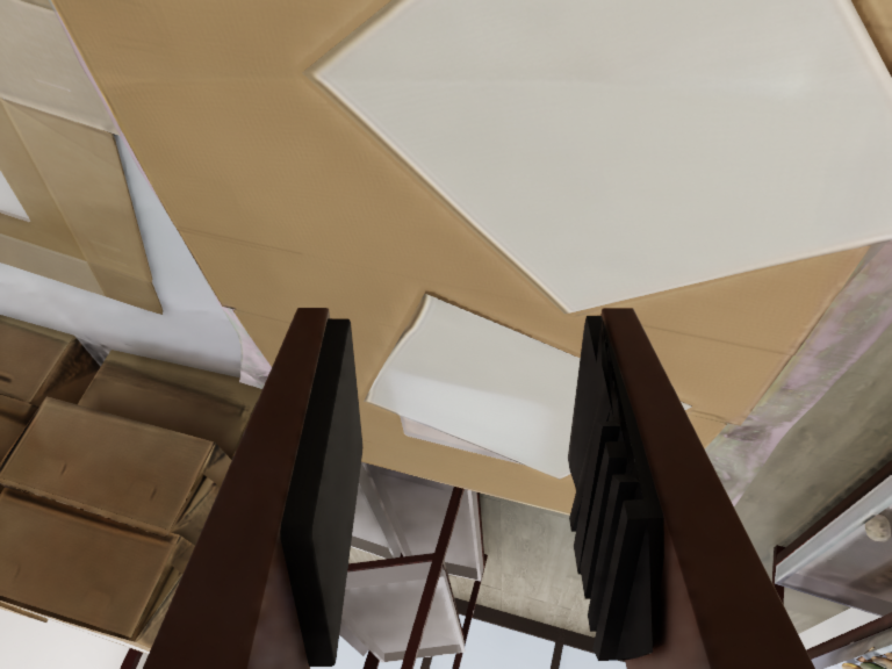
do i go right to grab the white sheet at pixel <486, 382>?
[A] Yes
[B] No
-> A
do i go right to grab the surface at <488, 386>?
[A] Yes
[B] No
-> A
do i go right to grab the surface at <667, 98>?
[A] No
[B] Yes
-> B
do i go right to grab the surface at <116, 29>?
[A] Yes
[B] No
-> B
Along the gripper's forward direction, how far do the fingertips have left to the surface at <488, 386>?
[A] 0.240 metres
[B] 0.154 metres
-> A
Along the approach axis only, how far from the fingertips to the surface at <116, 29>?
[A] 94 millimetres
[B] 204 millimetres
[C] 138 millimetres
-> B
